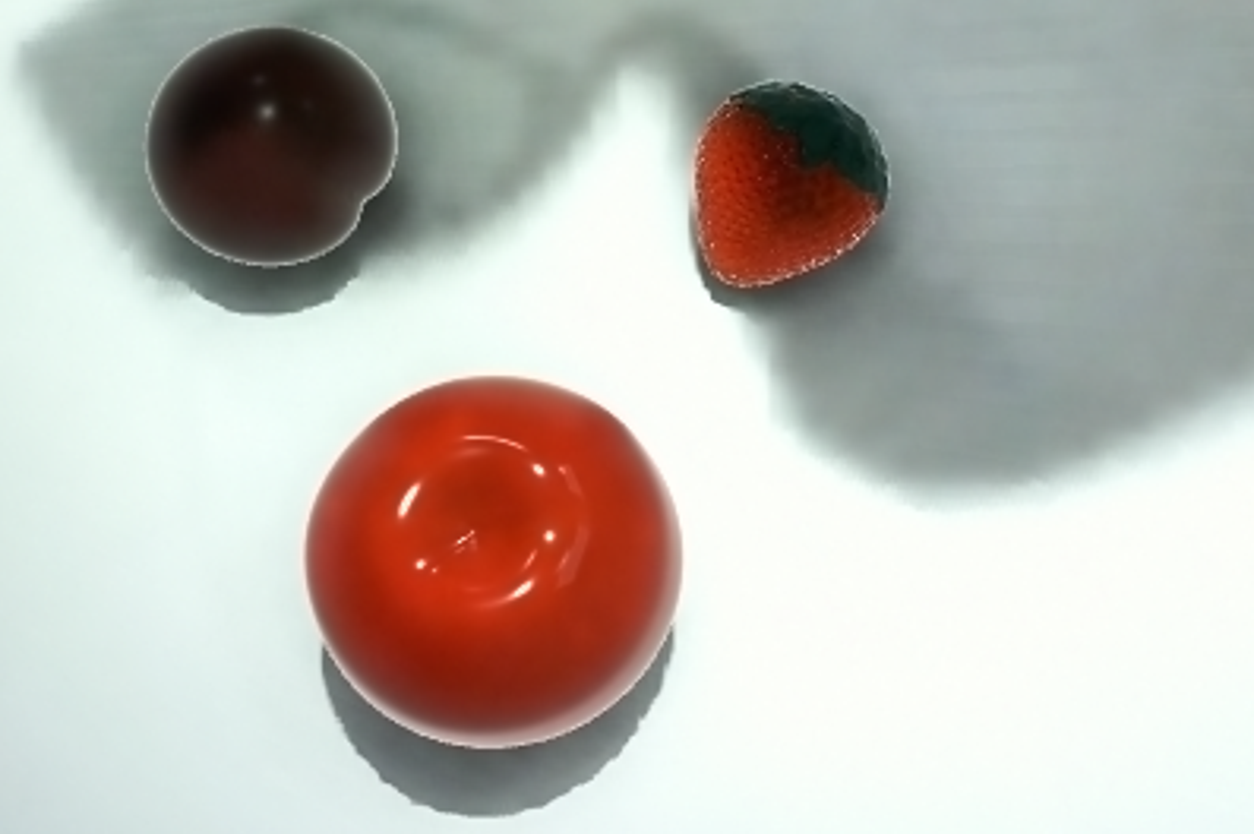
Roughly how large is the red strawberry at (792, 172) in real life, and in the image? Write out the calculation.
Actual span ≈ 4.4 cm
Endpoints: (695, 205), (881, 143)
Span in the image = √((881 - 695)² + (205 - 143)²) = 196 px
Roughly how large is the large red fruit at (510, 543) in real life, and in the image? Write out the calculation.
Actual span ≈ 7.1 cm
Endpoints: (360, 694), (628, 426)
Span in the image = √((628 - 360)² + (694 - 426)²) = 379 px
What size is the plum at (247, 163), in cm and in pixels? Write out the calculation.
Actual span ≈ 5.3 cm
Endpoints: (181, 230), (356, 55)
Span in the image = √((356 - 181)² + (230 - 55)²) = 247 px
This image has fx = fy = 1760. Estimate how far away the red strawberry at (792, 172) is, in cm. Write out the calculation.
Depth = focal length · actual span / span in the image = 1760 · 4.4 / 196 = 39.5 cm
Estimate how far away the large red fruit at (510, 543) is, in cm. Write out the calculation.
Depth = focal length · actual span / span in the image = 1760 · 7.1 / 379 = 33.0 cm
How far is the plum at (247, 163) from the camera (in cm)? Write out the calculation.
Depth = focal length · actual span / span in the image = 1760 · 5.3 / 247 = 37.8 cm
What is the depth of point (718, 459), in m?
0.403
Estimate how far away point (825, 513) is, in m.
0.401
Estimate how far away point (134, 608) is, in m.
0.382
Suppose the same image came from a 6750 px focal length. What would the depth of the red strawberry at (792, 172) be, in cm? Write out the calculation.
Depth = focal length · actual span / span in the image = 6750 · 4.4 / 196 = 151.5 cm
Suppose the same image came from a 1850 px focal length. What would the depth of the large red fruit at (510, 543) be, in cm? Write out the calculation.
Depth = focal length · actual span / span in the image = 1850 · 7.1 / 379 = 34.7 cm
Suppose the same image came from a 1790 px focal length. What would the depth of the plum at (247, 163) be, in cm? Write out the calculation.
Depth = focal length · actual span / span in the image = 1790 · 5.3 / 247 = 38.4 cm
